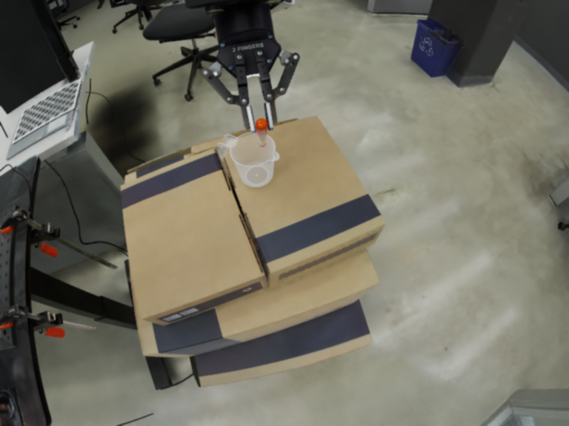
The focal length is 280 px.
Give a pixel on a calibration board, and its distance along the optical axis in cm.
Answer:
[32,121], 66.5 cm

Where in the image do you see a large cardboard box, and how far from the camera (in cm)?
(310, 299), 56.1 cm

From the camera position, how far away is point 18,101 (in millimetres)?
718

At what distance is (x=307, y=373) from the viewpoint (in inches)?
39.45

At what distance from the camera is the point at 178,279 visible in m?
0.472

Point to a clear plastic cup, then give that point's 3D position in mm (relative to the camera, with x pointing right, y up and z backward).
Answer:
(258,162), at (-54, 106, -581)

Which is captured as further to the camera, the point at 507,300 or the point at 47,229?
the point at 507,300

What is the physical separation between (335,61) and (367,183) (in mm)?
1147

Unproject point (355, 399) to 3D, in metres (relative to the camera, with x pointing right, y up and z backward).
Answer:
(0.291, -0.759, -0.945)

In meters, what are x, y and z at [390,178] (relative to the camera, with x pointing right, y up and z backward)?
(0.571, 0.185, -1.430)

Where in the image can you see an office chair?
(179,28)

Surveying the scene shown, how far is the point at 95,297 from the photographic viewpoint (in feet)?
2.301

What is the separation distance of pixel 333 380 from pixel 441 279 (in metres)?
0.689

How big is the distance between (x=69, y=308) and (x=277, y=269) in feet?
1.920

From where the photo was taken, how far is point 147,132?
1594 millimetres

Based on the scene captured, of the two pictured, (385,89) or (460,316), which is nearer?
(460,316)

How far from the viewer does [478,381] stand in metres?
0.930

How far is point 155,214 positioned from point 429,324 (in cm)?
117.3

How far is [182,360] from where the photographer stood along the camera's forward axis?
3.324 feet

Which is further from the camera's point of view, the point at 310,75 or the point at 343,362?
the point at 310,75

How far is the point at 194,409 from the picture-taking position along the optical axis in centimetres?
91.7
